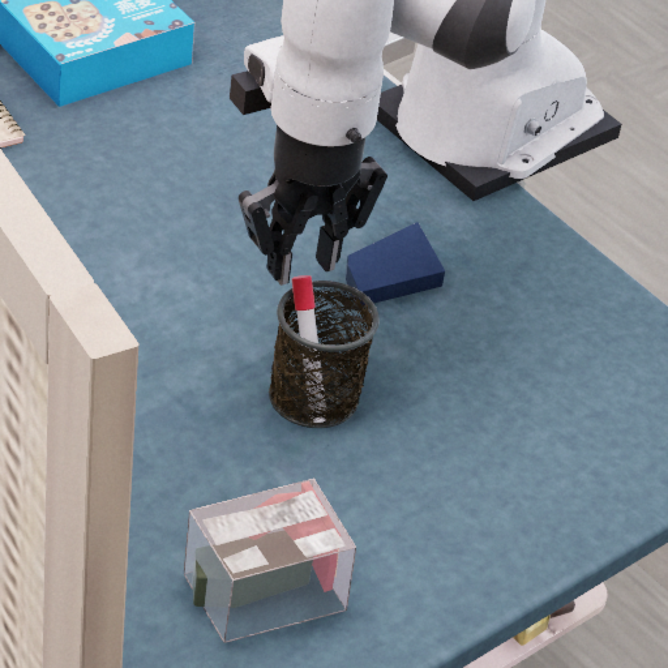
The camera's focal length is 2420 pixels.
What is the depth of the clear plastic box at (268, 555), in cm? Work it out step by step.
True size ≈ 11.1 cm
Opposite edges: (252, 494), (287, 626)
Apparent size = √((287 − 252)² + (626 − 494)²) = 137 px
Depth = focal length × true size / apparent size = 2420 × 11.1 / 137 = 196.1 cm
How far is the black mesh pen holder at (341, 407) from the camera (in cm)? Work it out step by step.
True size ≈ 13.2 cm
Opposite edges: (300, 425), (336, 281)
Apparent size = √((336 − 300)² + (425 − 281)²) = 148 px
Depth = focal length × true size / apparent size = 2420 × 13.2 / 148 = 215.8 cm
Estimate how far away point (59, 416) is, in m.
0.81
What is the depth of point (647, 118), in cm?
381.5
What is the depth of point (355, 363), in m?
2.12
